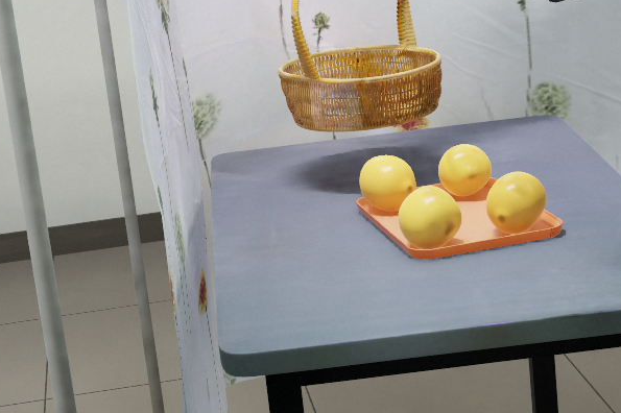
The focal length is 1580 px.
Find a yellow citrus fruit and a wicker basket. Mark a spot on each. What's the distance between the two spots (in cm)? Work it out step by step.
Yellow citrus fruit: at (376, 183), depth ≈ 222.1 cm
Wicker basket: at (368, 102), depth ≈ 229.7 cm
Gap across the image ≈ 11.8 cm
Depth gap = 229.7 - 222.1 = 7.6 cm
Total distance = √(gap across the image² + depth gap²) = √(11.8² + 7.6²) = 14.0 cm
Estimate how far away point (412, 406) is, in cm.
345.3
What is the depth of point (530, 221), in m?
2.064
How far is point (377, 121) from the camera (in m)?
2.310
